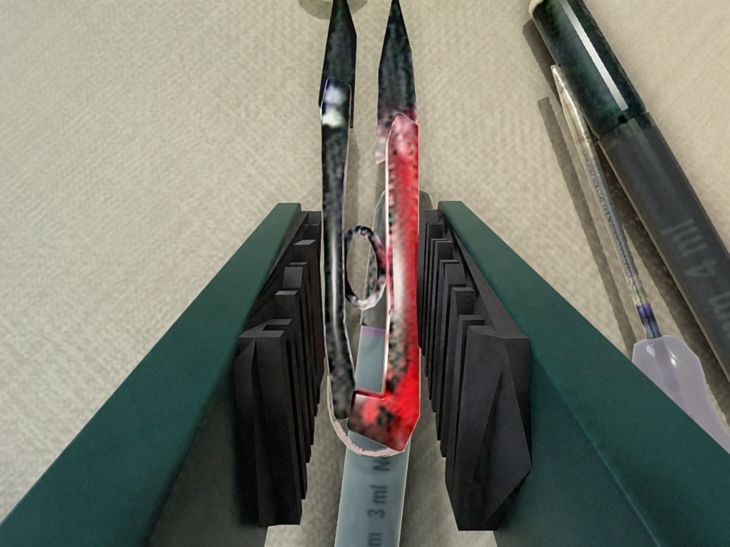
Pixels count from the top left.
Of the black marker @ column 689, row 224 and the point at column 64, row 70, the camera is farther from the point at column 64, row 70.
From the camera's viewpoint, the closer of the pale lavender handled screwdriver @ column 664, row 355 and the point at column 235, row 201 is the pale lavender handled screwdriver @ column 664, row 355.
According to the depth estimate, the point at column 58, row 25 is 143 millimeters from the camera.
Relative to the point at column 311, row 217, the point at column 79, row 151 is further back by 68 millimeters.
